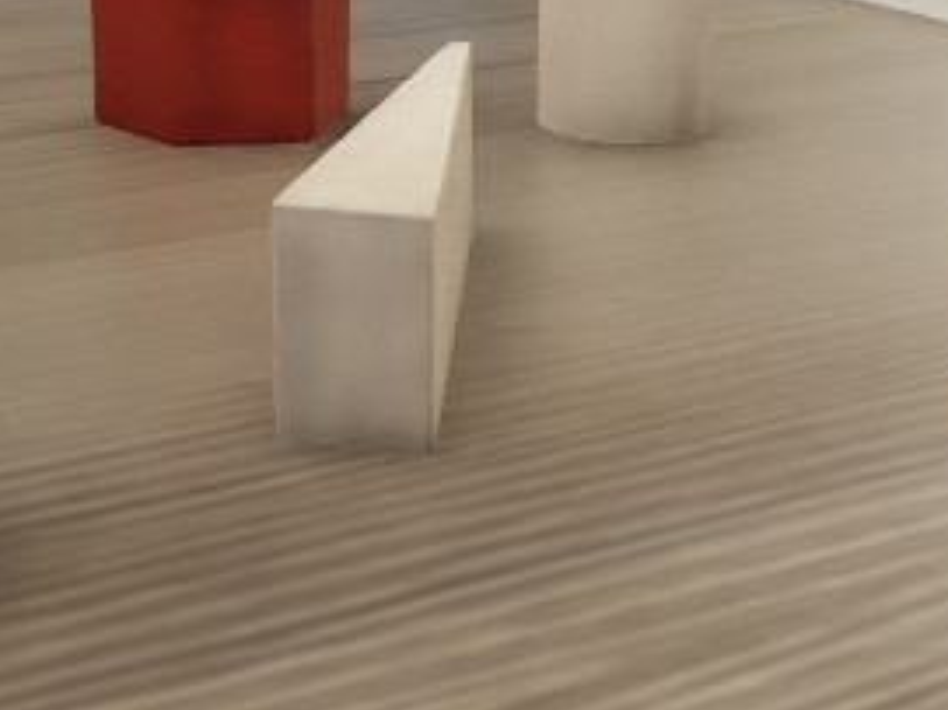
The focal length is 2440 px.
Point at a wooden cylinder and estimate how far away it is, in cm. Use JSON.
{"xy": [648, 36], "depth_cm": 41.1}
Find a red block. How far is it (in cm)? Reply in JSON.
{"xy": [183, 61], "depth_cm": 39.9}
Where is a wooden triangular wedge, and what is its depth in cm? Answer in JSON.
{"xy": [386, 344], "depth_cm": 28.0}
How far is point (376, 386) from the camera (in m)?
0.282
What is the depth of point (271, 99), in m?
0.406
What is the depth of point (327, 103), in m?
0.417
